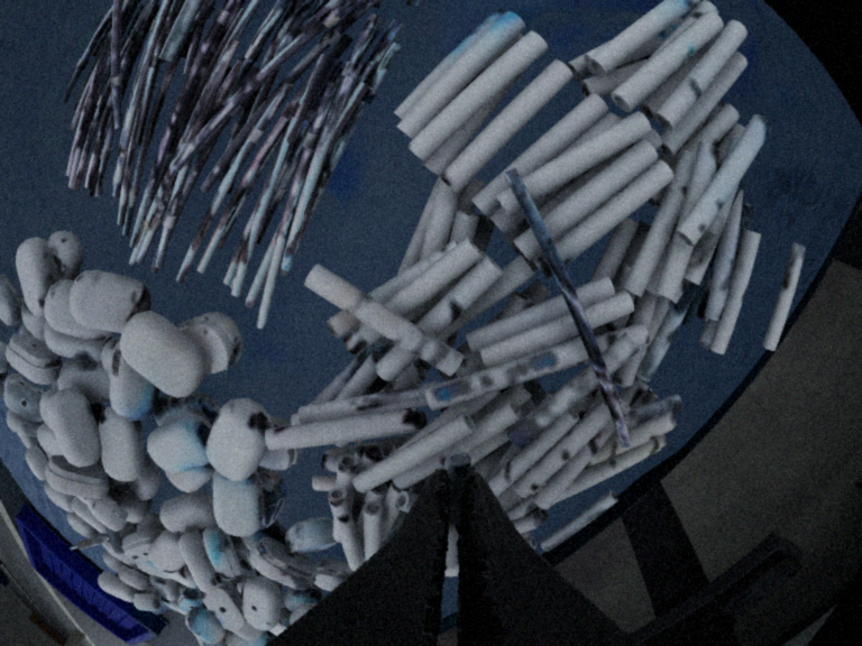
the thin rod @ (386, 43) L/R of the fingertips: left
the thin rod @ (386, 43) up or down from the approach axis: up
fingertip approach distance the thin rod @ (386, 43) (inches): 1.4
